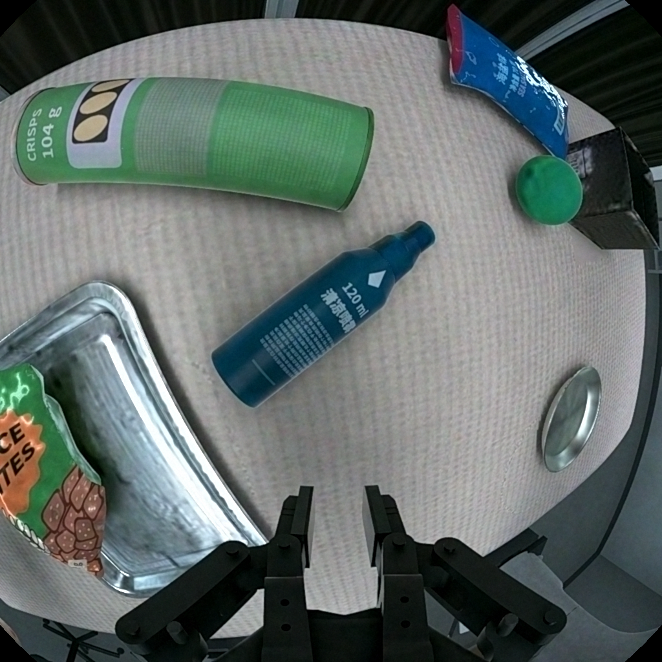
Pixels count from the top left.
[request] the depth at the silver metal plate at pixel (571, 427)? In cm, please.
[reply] 30.3 cm.
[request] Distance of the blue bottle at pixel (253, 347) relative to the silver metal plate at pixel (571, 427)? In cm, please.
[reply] 40.7 cm.
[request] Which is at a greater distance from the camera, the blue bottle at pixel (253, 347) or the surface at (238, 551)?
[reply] The blue bottle at pixel (253, 347).
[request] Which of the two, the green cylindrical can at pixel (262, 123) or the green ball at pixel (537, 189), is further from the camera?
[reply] The green ball.
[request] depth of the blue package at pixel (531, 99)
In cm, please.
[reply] 18.2 cm.
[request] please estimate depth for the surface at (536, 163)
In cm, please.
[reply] 18.9 cm.
